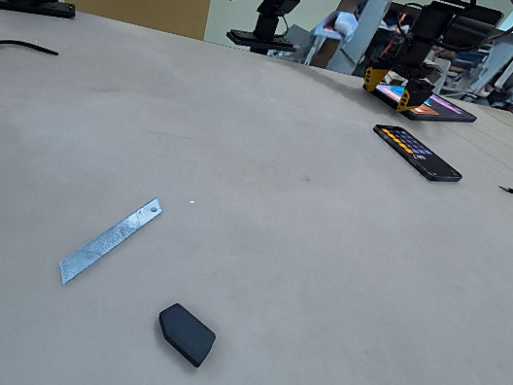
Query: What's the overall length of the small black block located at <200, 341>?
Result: approximately 4.1 centimetres
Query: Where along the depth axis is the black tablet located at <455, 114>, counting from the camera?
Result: approximately 70.1 centimetres
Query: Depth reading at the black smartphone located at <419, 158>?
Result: approximately 46.8 centimetres
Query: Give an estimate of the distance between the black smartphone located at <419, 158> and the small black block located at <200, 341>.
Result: approximately 47.0 centimetres
